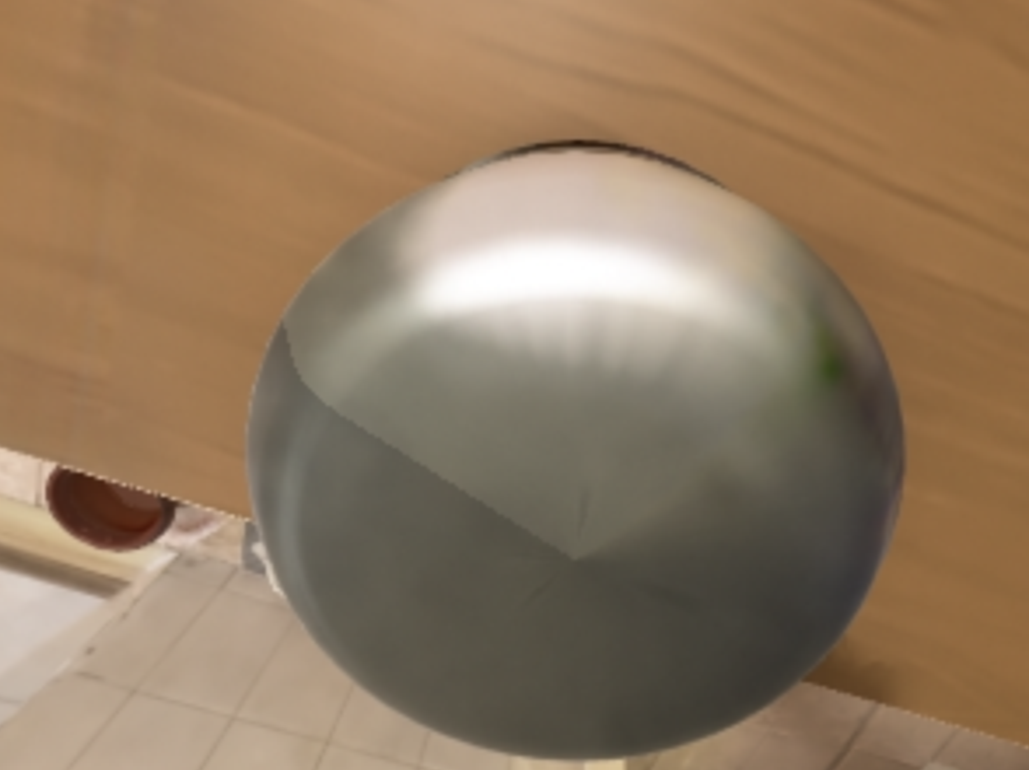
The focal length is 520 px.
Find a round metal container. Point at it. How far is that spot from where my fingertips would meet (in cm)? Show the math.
Where the fingertips would meet: at (562, 760), depth ≈ 8.4 cm
Round metal container: at (659, 463), depth ≈ 7.4 cm
Forward = object depth - fingertip depth = 7.4 - 8.4 = -1.0 cm
Right of the fingertips ≈ 1.4 cm
Down from the fingertips ≈ -5.1 cm
Total distance = √(forward² + right² + down²) = √((-1.0)² + 1.4² + (-5.1)²) = 5.4 cm
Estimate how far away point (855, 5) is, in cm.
11.0
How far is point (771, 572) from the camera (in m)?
0.080
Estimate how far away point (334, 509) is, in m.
0.077
